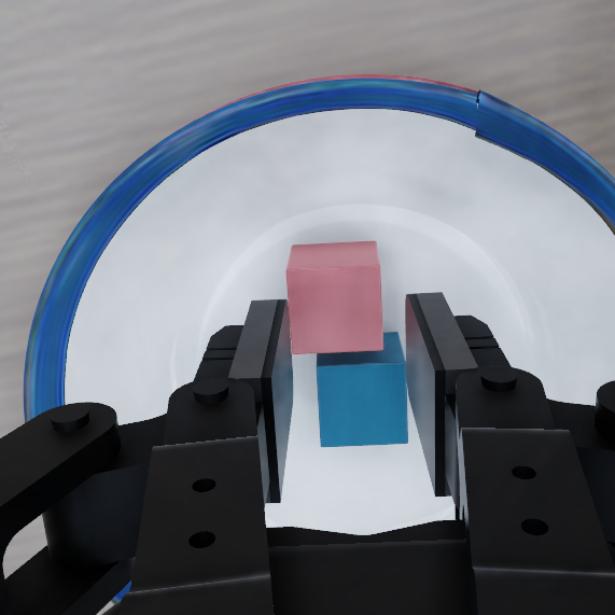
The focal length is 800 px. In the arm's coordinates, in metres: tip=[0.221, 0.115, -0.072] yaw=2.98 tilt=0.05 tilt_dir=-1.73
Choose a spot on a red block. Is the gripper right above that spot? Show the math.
Red block: at (330, 277)
Going straight down, the gripper lands at: (346, 317)
Gap right in the image: about -0.004 m
Gap up in the image: about 0.010 m
Image right, in the arm's axes = (cos(yaw), sin(yaw)) = (cos(2.98), sin(2.98)) = (-0.987, 0.161)
Image up, in the arm's axes = (-sin(yaw), cos(yaw)) = (-0.161, -0.987)
Move = gap right * image right + gap up * image up = -0.004 * (-0.987, 0.161) + 0.010 * (-0.161, -0.987) = (0.002, -0.011) m
New position = tip + move = (0.221, 0.115) + (0.002, -0.011) = (0.223, 0.104) m
Length of the move = sqrt(0.002^2 + (-0.011)^2) = 0.011 m
Lined up (within 0.02 m)? 0.011 < 0.02, so yes
